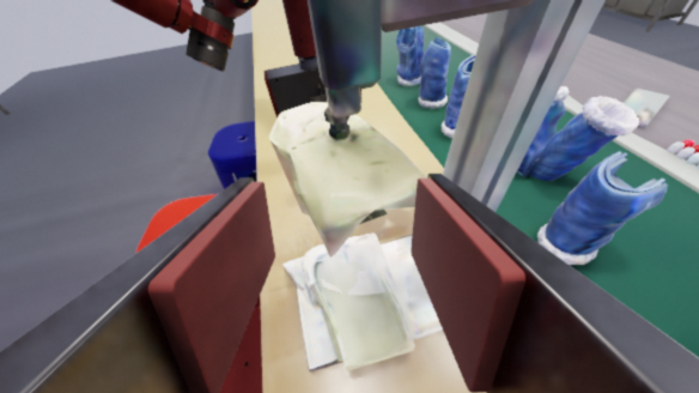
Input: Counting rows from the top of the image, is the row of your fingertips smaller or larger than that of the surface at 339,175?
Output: Larger.
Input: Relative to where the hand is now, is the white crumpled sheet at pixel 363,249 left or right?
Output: right
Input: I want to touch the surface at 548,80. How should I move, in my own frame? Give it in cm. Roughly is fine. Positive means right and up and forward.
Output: 13, 4, 12
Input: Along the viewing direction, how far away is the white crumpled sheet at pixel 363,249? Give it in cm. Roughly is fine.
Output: 36
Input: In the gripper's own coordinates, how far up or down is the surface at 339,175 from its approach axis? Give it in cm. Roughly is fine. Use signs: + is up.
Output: -1
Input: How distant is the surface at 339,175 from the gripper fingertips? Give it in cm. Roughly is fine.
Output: 8
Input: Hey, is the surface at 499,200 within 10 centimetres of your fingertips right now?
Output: Nope.
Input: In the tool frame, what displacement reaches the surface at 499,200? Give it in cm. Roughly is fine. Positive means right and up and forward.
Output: 15, -6, 17
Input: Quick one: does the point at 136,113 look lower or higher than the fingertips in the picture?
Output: Higher.
